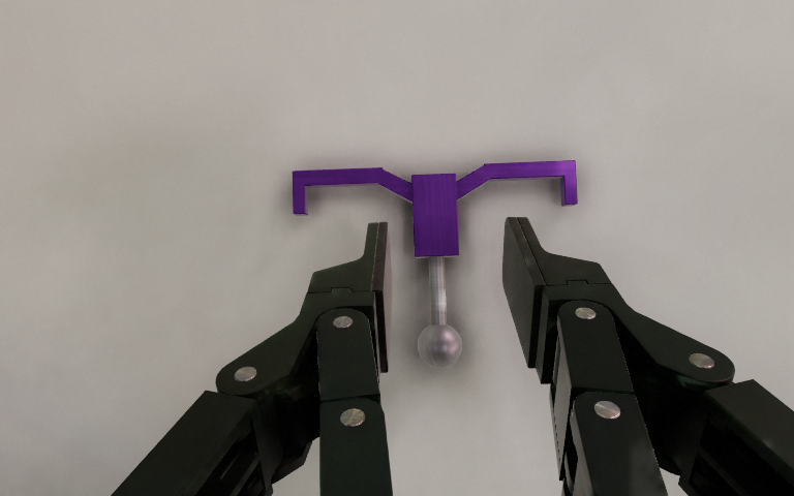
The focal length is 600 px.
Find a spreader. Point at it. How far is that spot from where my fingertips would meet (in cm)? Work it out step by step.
Where the fingertips would meet: pixel (446, 249), depth ~ 16.6 cm
Spreader: pixel (444, 191), depth ~ 18.7 cm
Ahead = object depth - fingertip depth = 18.7 - 16.6 = 2.1 cm
Right of the fingertips ~ 0.1 cm
Down from the fingertips ~ -1.8 cm
Distance = sqrt(ahead**2 + right**2 + down**2) = sqrt(2.1**2 + 0.1**2 + (-1.8)**2) = 2.8 cm
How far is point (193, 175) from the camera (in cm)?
19.7
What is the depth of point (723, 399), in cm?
9.5
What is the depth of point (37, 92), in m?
0.199
